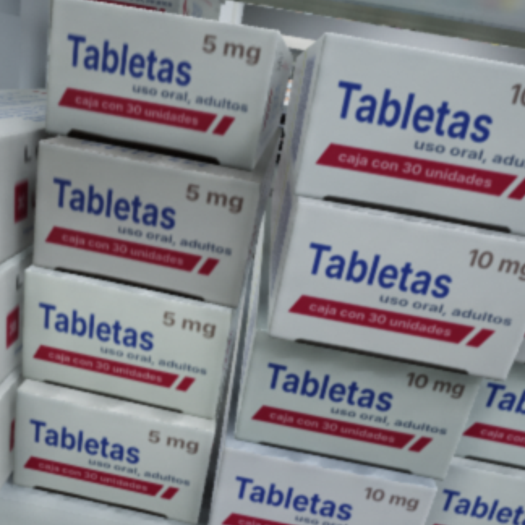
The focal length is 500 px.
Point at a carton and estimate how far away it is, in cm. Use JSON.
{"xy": [204, 64], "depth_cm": 9.2}
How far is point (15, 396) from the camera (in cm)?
10.9
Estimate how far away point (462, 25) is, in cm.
64.3
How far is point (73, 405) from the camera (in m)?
0.104
